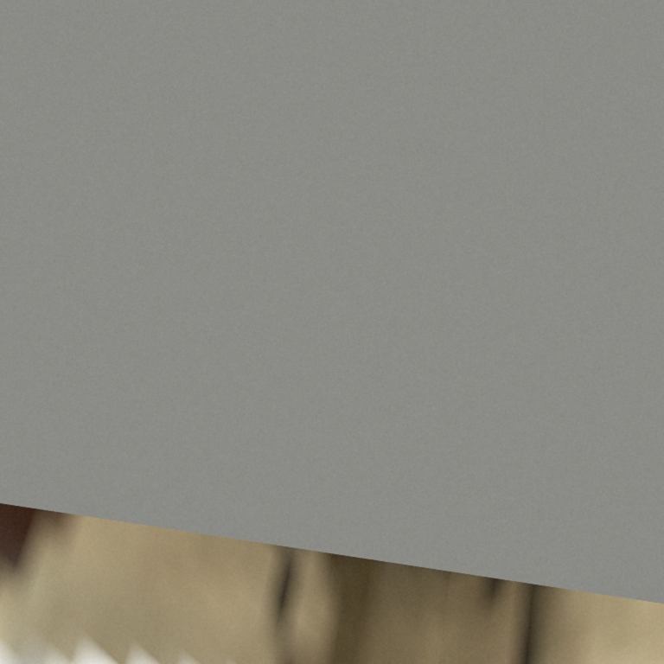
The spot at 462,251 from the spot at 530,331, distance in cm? About 34 centimetres apart.
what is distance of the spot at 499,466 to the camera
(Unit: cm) Maybe 242 centimetres.
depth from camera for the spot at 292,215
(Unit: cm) 221 centimetres from the camera.
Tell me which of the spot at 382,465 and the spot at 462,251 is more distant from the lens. the spot at 382,465
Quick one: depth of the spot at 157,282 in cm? 239 centimetres or so.
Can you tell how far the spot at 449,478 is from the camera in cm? I'd say 248 centimetres.
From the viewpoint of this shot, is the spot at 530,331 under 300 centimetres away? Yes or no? yes
